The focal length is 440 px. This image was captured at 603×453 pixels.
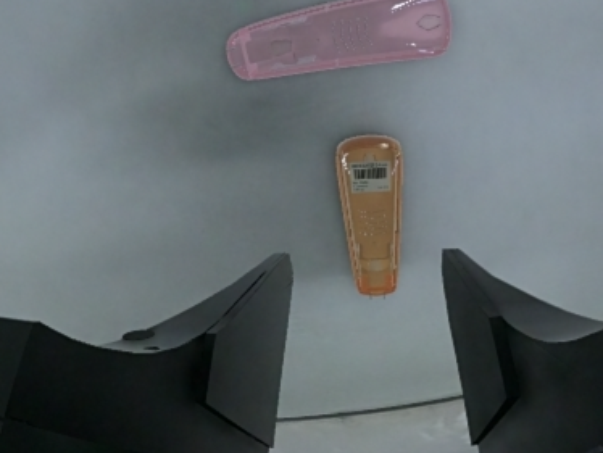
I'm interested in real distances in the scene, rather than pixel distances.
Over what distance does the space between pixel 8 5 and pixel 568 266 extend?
33.0 cm

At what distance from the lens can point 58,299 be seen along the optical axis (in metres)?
0.278

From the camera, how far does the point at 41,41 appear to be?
17.6 cm

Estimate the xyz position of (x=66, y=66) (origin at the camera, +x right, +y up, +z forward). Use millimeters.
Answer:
(-116, 74, 183)

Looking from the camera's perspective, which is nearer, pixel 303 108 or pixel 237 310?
pixel 237 310

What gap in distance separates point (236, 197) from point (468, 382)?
0.461 feet

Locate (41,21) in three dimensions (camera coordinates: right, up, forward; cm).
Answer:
(-13.0, 9.4, 17.1)

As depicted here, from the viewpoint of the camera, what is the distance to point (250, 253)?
0.760ft

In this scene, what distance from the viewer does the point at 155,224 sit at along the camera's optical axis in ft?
0.750

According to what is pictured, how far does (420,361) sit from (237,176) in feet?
0.548

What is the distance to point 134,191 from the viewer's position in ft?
0.715

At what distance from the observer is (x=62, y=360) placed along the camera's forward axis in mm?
47

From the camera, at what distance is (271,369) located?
0.128 metres

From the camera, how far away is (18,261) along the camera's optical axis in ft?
0.865

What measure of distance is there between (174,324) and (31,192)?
0.194 metres

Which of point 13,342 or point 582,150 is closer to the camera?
point 13,342

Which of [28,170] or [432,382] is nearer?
[28,170]
